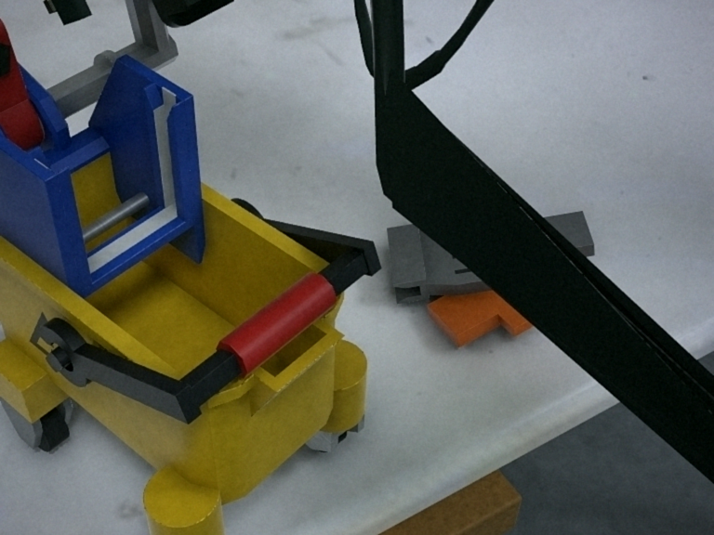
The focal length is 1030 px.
Point (297, 154) closer than the bail at pixel (132, 384)?
No
Point (233, 221) closer than point (581, 324)?
No
Point (15, 178) closer than point (27, 475)?
Yes
Point (664, 419) closer than point (231, 304)?
Yes
So how far is point (15, 178) from point (231, 304)? Tell me briefly.
About 11.8cm apart.
